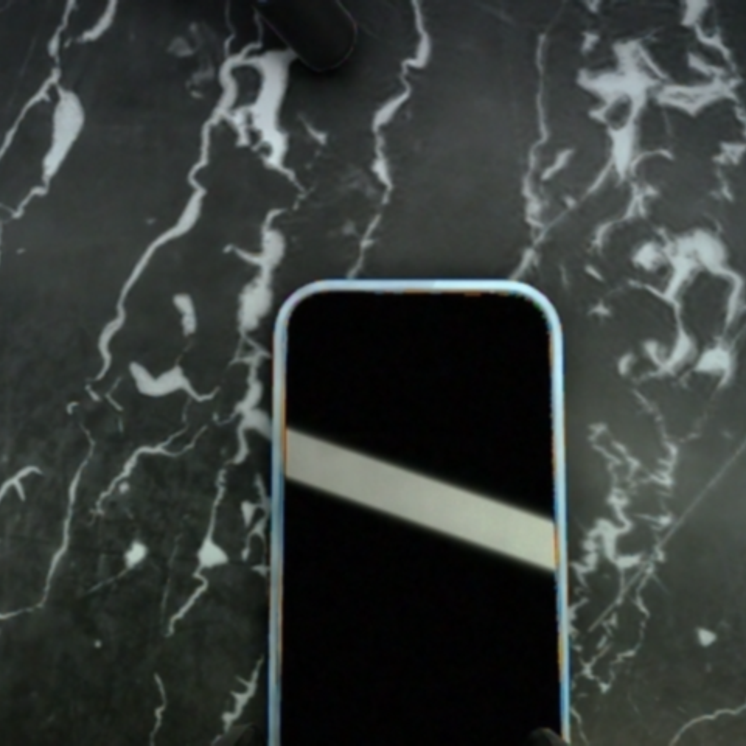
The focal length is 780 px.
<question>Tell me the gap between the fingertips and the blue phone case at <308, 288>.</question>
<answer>approximately 4.3 inches</answer>
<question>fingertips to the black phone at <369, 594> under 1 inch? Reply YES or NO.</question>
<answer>NO</answer>
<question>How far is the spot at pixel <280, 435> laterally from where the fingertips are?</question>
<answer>1.1 inches left</answer>
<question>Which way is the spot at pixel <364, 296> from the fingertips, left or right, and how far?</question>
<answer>0.3 inches left</answer>
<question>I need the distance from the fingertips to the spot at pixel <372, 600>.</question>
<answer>approximately 2.5 inches</answer>
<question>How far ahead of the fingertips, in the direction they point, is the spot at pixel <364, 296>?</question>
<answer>approximately 4.0 inches</answer>
